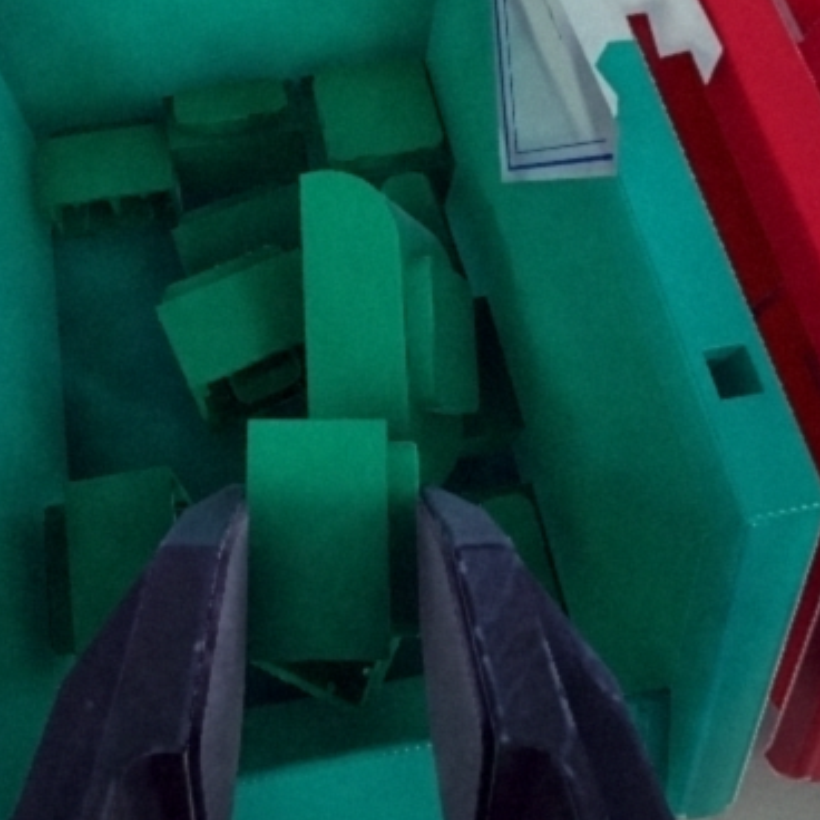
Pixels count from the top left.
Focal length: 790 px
**the large green block seen at (411, 342) or the green block seen at (79, 174) closer to fingers
[A] the large green block [B] the green block**
[A] the large green block

